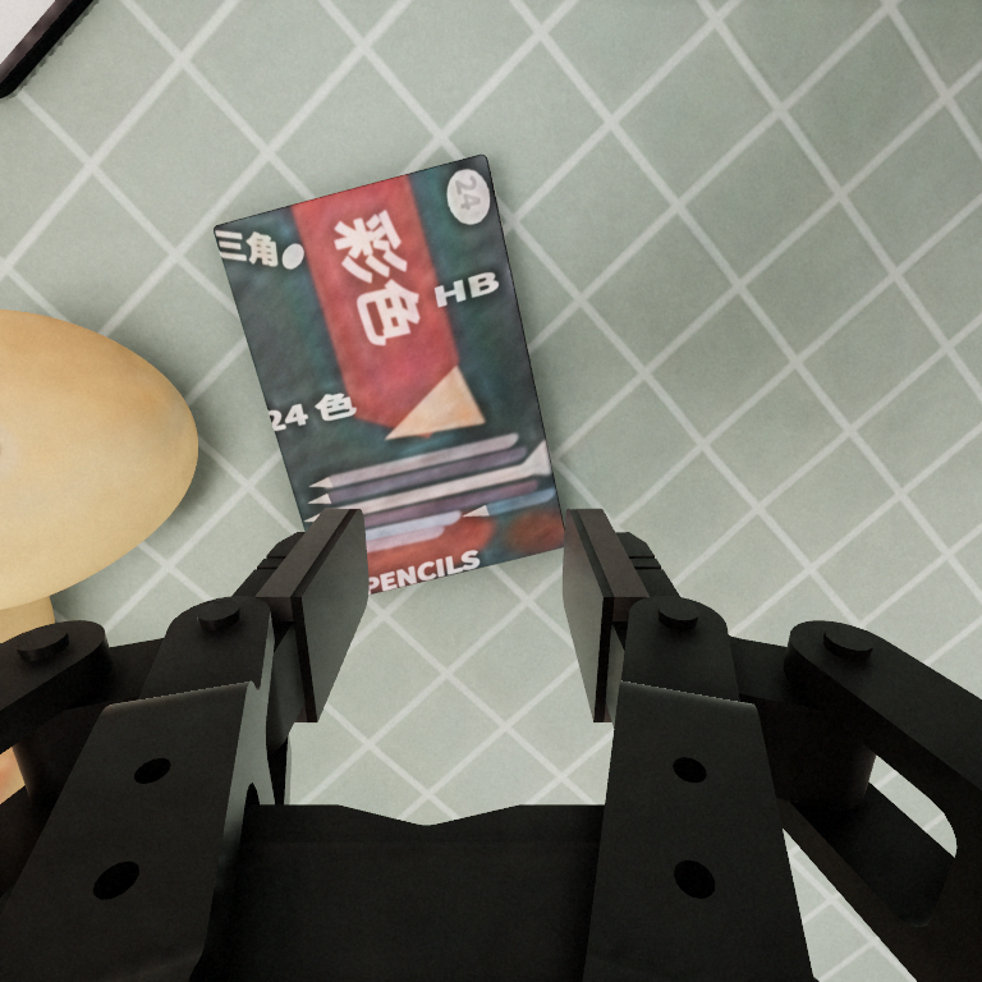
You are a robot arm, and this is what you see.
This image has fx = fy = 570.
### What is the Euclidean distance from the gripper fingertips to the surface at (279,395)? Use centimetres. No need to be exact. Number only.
12

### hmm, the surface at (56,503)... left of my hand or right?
left

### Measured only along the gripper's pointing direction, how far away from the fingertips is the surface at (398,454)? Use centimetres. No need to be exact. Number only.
9

